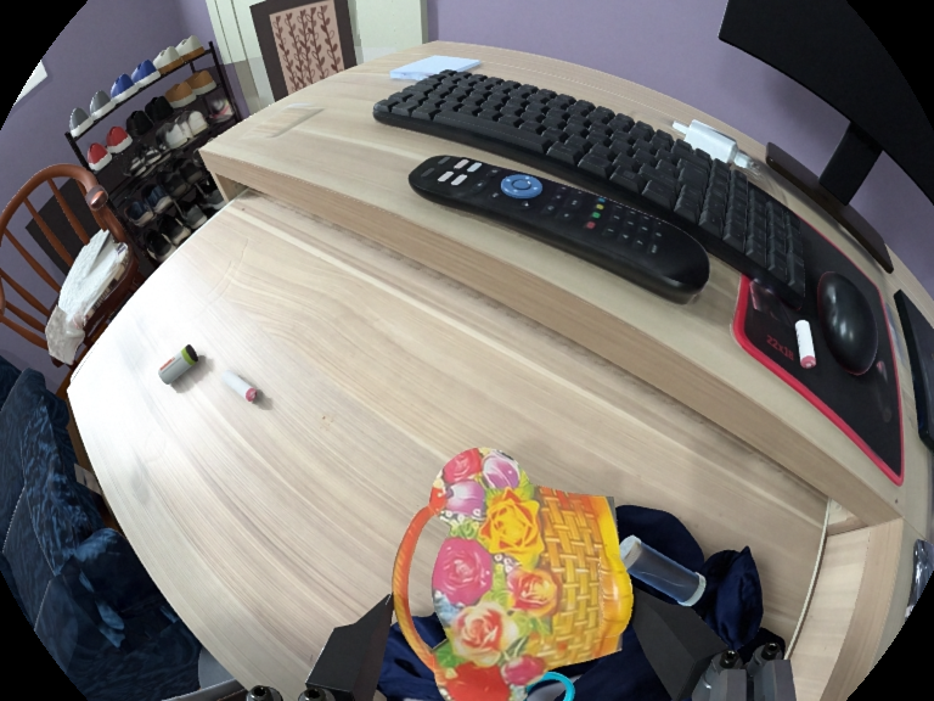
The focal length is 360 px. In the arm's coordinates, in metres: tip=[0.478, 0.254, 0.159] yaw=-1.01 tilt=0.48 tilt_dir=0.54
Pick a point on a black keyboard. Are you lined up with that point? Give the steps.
Black keyboard: pixel (543, 138)
Where the gripper would land: (494, 572)
Gap right in the picture ~ 0.038 m
Gap up in the picture ~ 0.263 m
Picture right, in the arm's axes = (cos(yaw), sin(yaw)) = (cos(-1.01), sin(-1.01)) = (0.532, -0.847)
Picture up, in the arm's axes = (-sin(yaw), cos(yaw)) = (0.847, 0.532)
Move = gap right * picture right + gap up * picture up = 0.038 * (0.532, -0.847) + 0.263 * (0.847, 0.532) = (0.243, 0.108) m
Target = tip + move = (0.478, 0.254) + (0.243, 0.108) = (0.721, 0.362) m
Distance to move = sqrt(0.243**2 + 0.108**2) = 0.266 m
Lined up (within 0.02 m)? 0.266 >= 0.02, so no
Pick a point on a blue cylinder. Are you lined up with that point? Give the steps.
Blue cylinder: pixel (642, 568)
Where the gripper would land: (494, 572)
Gap right in the picture ~ 0.073 m
Gap up in the picture ~ -0.004 m
Picture right, in the arm's axes = (cos(yaw), sin(yaw)) = (cos(-1.01), sin(-1.01)) = (0.532, -0.847)
Picture up, in the arm's axes = (-sin(yaw), cos(yaw)) = (0.847, 0.532)
Move = gap right * picture right + gap up * picture up = 0.073 * (0.532, -0.847) + (-0.004) * (0.847, 0.532) = (0.035, -0.064) m
Target = tip + move = (0.478, 0.254) + (0.035, -0.064) = (0.513, 0.190) m
Distance to move = sqrt(0.035**2 + (-0.064)**2) = 0.073 m
Lined up (within 0.02 m)? 0.073 >= 0.02, so no
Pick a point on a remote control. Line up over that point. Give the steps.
Remote control: pixel (579, 230)
Where the gripper would land: (494, 572)
Gap right in the picture ~ 0.041 m
Gap up in the picture ~ 0.160 m
Picture right, in the arm's axes = (cos(yaw), sin(yaw)) = (cos(-1.01), sin(-1.01)) = (0.532, -0.847)
Picture up, in the arm's axes = (-sin(yaw), cos(yaw)) = (0.847, 0.532)
Move = gap right * picture right + gap up * picture up = 0.041 * (0.532, -0.847) + 0.160 * (0.847, 0.532) = (0.157, 0.050) m
Target = tip + move = (0.478, 0.254) + (0.157, 0.050) = (0.635, 0.304) m
Distance to move = sqrt(0.157**2 + 0.050**2) = 0.165 m
Lined up already (within 0.02 m)? 0.165 >= 0.02, so no
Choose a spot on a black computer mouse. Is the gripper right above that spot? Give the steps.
Black computer mouse: pixel (857, 353)
Where the gripper would land: (494, 572)
Gap right in the picture ~ 0.242 m
Gap up in the picture ~ 0.086 m
Picture right, in the arm's axes = (cos(yaw), sin(yaw)) = (cos(-1.01), sin(-1.01)) = (0.532, -0.847)
Picture up, in the arm's axes = (-sin(yaw), cos(yaw)) = (0.847, 0.532)
Move = gap right * picture right + gap up * picture up = 0.242 * (0.532, -0.847) + 0.086 * (0.847, 0.532) = (0.202, -0.159) m
Target = tip + move = (0.478, 0.254) + (0.202, -0.159) = (0.680, 0.095) m
Distance to move = sqrt(0.202**2 + (-0.159)**2) = 0.257 m
Lined up (within 0.02 m)? 0.257 >= 0.02, so no
